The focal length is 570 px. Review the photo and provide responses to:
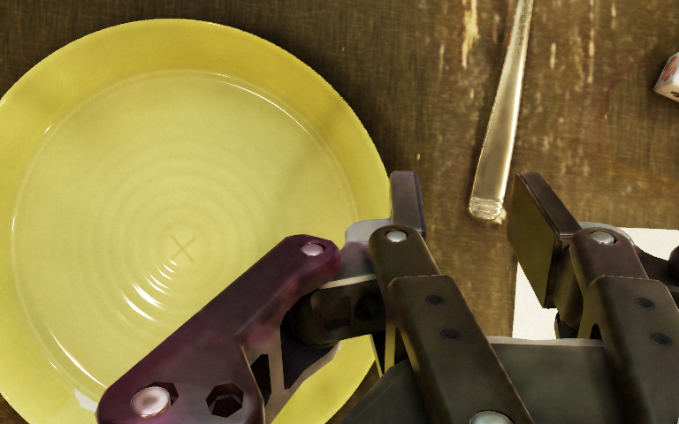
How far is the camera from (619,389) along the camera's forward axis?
3.30 inches

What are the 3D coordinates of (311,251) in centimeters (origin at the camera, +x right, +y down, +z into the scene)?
(-0.6, 0.8, 11.7)

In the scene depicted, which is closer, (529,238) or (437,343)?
(437,343)

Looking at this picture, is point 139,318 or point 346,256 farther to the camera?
point 139,318

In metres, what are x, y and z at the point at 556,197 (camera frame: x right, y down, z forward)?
(0.056, -0.004, 0.147)

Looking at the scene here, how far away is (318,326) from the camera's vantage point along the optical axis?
0.395 ft

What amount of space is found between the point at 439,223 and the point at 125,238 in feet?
0.445

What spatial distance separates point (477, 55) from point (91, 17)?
0.553 ft

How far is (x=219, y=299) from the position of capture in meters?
0.104

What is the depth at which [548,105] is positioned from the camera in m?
0.240

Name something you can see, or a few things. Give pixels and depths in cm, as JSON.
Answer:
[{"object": "metal spoon", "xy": [487, 165], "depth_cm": 23.7}]

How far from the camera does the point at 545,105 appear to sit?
0.788 ft

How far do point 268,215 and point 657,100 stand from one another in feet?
0.556

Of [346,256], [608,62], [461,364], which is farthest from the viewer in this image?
[608,62]

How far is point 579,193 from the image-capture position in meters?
0.240

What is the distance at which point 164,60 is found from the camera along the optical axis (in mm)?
240

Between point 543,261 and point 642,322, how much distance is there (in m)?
0.049

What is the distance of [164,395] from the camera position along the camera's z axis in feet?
0.269
